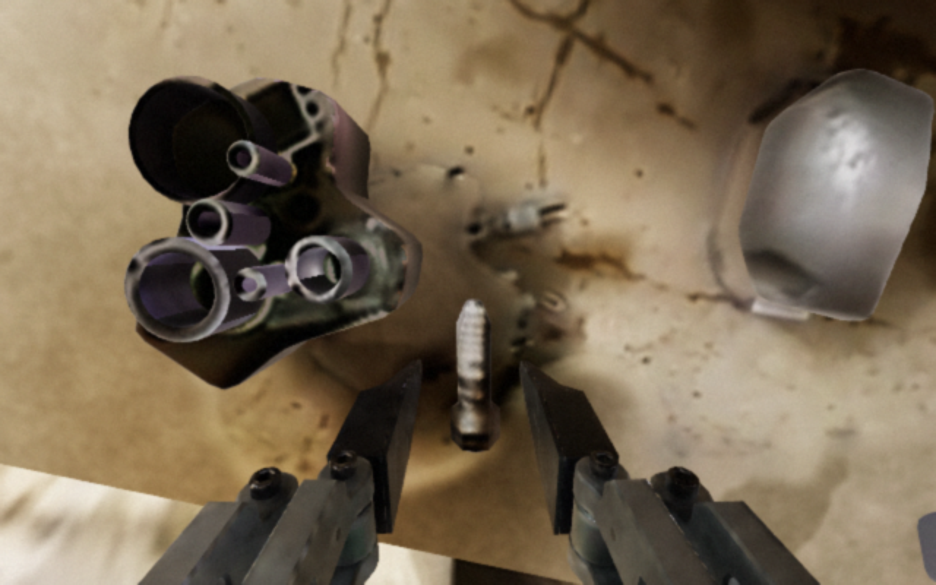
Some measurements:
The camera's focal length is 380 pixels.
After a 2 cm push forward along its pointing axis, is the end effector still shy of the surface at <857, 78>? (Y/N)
N
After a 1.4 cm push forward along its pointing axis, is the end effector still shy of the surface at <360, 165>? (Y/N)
Y
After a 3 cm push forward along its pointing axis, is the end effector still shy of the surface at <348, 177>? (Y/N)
N
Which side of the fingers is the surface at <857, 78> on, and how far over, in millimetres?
Right by 120 mm
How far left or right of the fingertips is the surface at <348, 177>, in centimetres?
Left by 4.2 cm
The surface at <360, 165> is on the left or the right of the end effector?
Left
